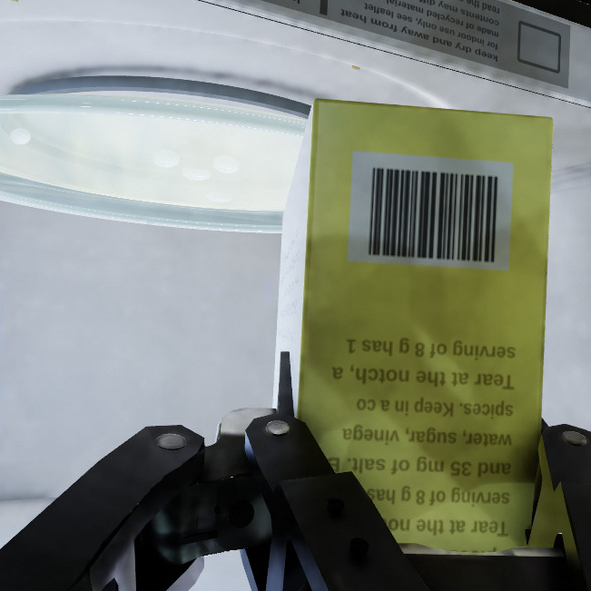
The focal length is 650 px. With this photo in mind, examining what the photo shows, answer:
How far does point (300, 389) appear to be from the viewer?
0.123 meters

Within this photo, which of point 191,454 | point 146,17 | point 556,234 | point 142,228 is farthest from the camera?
point 142,228

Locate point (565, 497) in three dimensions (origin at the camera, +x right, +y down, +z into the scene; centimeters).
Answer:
(4.0, 3.0, 9.6)

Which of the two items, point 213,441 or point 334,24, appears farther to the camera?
point 213,441

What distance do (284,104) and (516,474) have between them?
0.539ft

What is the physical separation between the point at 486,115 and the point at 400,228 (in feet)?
0.093

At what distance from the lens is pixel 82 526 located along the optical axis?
0.088 metres

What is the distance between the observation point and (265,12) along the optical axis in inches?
6.59

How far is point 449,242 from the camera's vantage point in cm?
12.6

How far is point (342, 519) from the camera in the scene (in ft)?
0.283

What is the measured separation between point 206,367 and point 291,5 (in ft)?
1.084

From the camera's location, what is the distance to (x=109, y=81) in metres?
0.231

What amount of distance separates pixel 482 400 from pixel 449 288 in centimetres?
2.3

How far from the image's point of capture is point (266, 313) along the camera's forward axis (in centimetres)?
48.9

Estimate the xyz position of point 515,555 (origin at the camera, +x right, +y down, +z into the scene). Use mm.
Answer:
(32, 37, 92)

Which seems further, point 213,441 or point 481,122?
point 213,441

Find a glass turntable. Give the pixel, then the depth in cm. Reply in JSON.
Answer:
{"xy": [182, 170], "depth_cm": 31.8}

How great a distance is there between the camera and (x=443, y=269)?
12.6 cm
